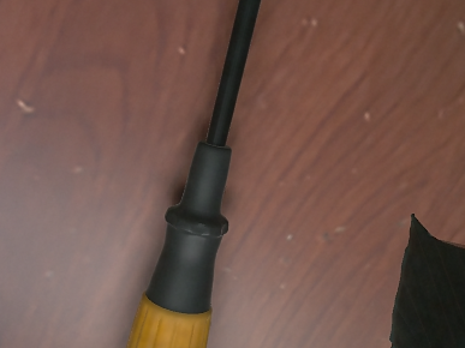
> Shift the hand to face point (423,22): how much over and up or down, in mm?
right: 60, then up: 11
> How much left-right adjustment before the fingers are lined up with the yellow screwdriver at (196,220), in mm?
right: 5
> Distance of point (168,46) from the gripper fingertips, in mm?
115
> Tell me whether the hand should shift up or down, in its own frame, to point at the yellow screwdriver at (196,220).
down
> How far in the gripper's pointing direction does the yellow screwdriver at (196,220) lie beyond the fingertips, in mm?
98
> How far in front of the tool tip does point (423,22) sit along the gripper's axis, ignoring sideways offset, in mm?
117
